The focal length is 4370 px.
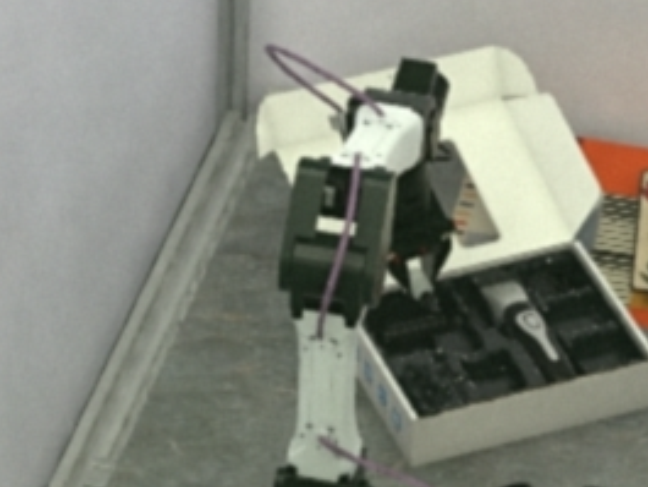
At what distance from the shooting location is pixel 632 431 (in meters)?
4.422

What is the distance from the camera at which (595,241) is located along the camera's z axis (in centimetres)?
463.0

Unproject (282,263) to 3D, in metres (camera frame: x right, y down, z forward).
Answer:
(-0.038, 0.018, 4.007)

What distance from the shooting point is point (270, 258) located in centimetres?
463.1

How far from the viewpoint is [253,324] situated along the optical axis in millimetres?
4545

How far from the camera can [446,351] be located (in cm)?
443.4

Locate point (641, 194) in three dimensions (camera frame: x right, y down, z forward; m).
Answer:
(0.340, -0.052, 4.680)

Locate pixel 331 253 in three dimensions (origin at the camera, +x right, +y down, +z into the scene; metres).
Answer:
(0.007, 0.009, 4.002)

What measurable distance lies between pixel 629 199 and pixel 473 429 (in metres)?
0.450

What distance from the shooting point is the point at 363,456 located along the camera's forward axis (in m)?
4.171

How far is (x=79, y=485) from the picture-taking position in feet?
14.429

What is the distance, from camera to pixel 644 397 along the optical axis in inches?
174.75

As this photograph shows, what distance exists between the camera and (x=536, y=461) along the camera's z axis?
14.386ft
